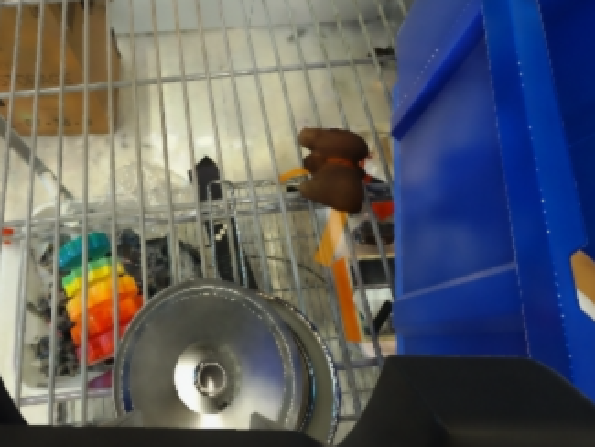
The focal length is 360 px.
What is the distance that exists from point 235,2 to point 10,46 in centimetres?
70.4

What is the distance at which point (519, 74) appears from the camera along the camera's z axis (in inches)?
6.09

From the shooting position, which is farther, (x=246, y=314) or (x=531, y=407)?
(x=246, y=314)

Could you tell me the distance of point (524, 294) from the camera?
140 mm

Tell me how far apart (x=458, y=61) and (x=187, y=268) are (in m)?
0.668

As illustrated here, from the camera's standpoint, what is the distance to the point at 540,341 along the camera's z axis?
13.2 centimetres

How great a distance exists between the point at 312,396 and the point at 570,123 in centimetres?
24.7

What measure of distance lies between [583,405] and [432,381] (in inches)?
0.55

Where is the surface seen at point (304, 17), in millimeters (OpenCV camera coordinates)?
(-14, -691, 1230)

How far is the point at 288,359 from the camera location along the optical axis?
20.4cm

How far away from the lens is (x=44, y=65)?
669 millimetres

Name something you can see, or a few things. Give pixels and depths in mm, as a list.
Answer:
- brown plush toy (346, 154): 263 mm

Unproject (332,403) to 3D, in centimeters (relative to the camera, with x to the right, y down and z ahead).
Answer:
(1.0, 9.3, 20.7)

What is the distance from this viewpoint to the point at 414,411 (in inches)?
1.84

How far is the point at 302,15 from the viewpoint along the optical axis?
1.220 meters

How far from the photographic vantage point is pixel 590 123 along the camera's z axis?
0.952ft

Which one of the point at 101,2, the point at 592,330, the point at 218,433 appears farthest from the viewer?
the point at 101,2
